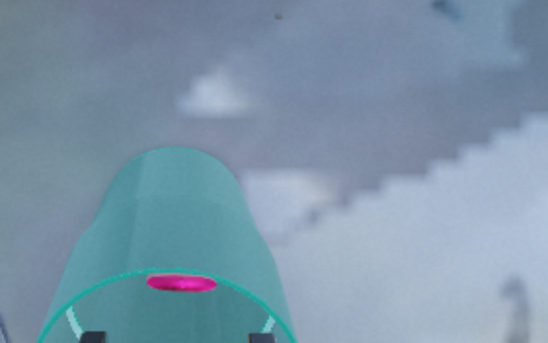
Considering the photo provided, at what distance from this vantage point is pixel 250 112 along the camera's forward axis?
37.6 cm

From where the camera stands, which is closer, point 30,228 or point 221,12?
point 221,12

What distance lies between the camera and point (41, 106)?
1.206ft

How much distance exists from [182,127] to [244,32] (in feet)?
0.162

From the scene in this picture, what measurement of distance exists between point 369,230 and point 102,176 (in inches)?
4.91

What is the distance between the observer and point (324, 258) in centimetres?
40.4

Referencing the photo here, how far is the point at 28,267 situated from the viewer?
394 millimetres

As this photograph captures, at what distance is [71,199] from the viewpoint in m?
0.384

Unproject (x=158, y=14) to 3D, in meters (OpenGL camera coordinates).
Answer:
(-0.048, 0.065, -0.358)

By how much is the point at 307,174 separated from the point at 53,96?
11.7 cm

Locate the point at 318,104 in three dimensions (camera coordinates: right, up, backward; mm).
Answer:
(19, 29, -378)

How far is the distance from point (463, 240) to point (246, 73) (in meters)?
0.129

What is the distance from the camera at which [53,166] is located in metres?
0.378

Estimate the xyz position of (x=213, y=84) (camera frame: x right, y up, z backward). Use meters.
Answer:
(-0.026, 0.037, -0.370)

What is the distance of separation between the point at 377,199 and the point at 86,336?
216 mm

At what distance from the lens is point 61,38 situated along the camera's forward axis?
1.175 feet

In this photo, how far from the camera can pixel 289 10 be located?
0.363 meters

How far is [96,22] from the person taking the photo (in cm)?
35.7

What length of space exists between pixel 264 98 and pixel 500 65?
0.101 meters
